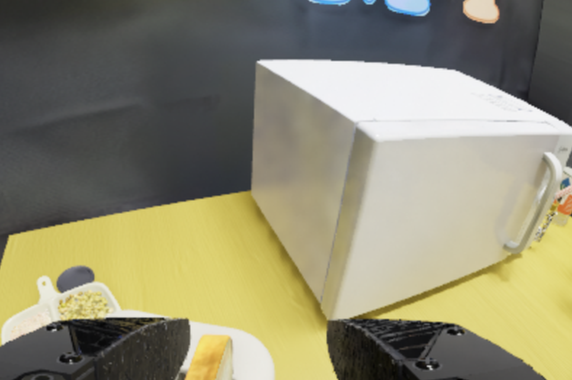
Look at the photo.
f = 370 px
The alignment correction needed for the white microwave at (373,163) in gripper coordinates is 9.0 cm right and 9.5 cm up.
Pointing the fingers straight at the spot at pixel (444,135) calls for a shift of 16.6 cm right and 12.7 cm up.
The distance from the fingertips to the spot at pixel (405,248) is 29.3 cm.
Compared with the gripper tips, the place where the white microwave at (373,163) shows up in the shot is higher.
